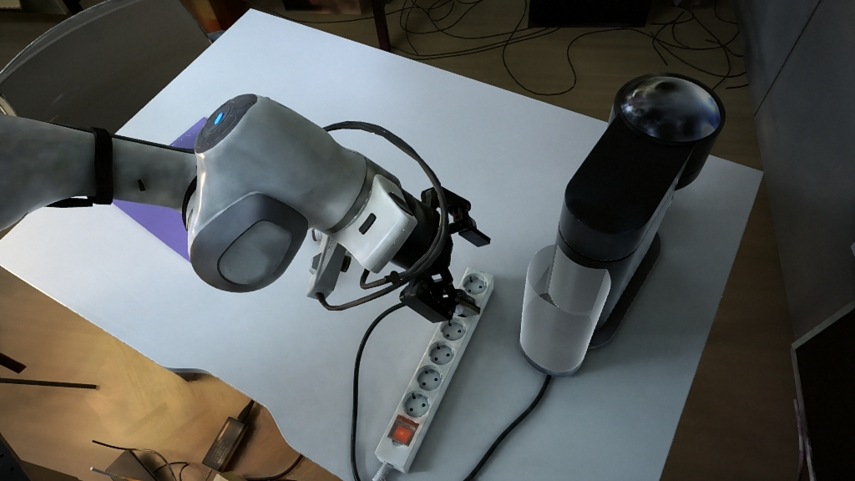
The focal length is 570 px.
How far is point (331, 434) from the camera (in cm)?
84.3
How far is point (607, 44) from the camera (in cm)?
233.1
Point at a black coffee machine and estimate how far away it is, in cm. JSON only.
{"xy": [639, 139], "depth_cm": 71.1}
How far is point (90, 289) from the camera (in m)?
1.02
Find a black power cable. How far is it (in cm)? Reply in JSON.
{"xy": [352, 449], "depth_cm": 81.1}
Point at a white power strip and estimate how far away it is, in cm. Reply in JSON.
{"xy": [411, 412], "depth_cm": 82.5}
